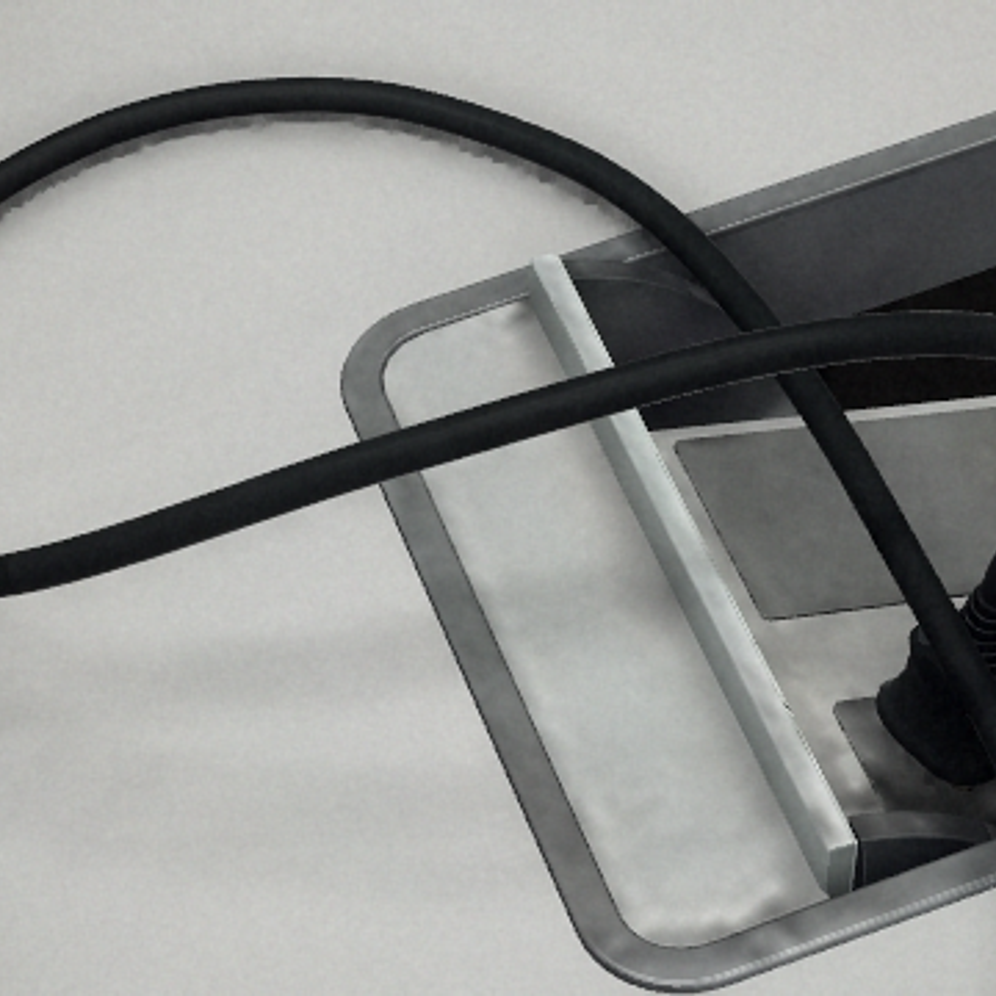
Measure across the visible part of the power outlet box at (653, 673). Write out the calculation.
Real size ≈ 4.0 cm
Endpoints: (534, 727), (749, 630)
Size in pixels = sqrt((749 - 534)^2 + (727 - 630)^2) = 236 px
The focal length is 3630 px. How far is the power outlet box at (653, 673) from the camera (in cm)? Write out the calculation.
Depth = focal length * real size / size in pixels = 3630 * 4.0 / 236 = 61.5 cm
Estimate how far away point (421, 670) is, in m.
0.615
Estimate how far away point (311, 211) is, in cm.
69.1
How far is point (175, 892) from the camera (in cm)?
58.9
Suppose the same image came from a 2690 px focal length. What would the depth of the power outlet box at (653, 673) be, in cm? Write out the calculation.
Depth = focal length * real size / size in pixels = 2690 * 4.0 / 236 = 45.6 cm
